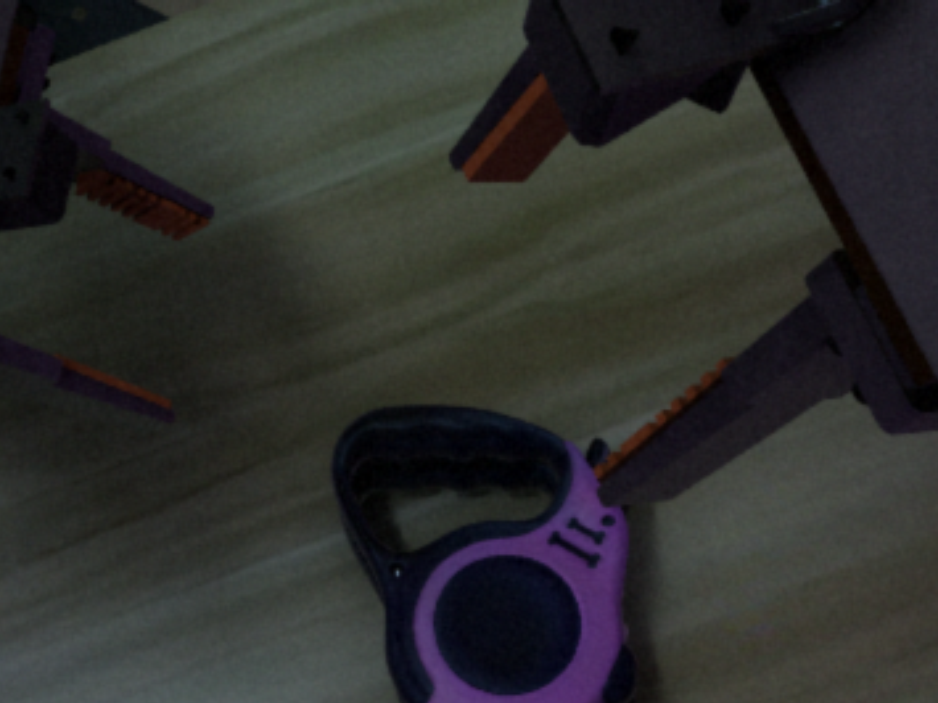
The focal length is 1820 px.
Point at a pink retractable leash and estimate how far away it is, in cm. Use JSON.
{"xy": [527, 659], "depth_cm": 59.8}
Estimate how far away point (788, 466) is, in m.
0.673
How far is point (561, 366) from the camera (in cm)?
69.9
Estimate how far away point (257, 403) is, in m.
0.710
